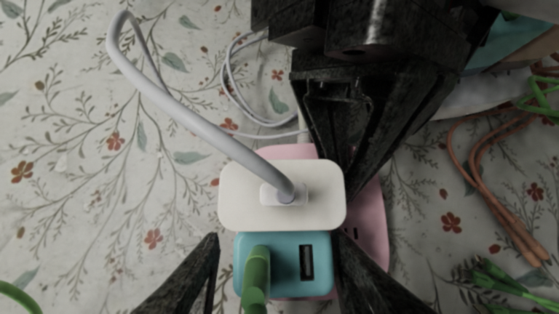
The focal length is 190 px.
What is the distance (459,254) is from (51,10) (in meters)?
0.434

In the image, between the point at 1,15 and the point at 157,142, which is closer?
the point at 157,142

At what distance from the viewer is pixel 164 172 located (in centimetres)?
15.8

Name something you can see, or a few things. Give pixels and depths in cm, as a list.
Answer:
- orange cable (512, 221): 14.4 cm
- white cable (151, 89): 3.5 cm
- green cable (519, 292): 13.5 cm

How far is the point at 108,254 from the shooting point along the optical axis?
0.474 feet

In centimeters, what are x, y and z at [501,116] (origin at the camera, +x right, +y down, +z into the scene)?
(20.6, -3.7, 17.6)

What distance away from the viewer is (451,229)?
0.505 ft

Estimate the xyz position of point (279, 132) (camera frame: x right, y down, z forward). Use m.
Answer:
(0.000, -0.022, 0.168)

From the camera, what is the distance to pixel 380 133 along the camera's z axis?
79 millimetres

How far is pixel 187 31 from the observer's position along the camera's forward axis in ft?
0.617

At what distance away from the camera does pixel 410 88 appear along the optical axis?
0.065 metres

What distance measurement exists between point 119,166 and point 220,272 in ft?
0.393

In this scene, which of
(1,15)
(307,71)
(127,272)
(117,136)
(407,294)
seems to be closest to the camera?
(407,294)

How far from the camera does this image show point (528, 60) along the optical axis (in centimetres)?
13.7

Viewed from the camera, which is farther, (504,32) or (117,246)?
(117,246)

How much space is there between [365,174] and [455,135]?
0.461 ft

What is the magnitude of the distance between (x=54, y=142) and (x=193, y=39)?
0.150m

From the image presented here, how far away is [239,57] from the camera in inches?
7.22
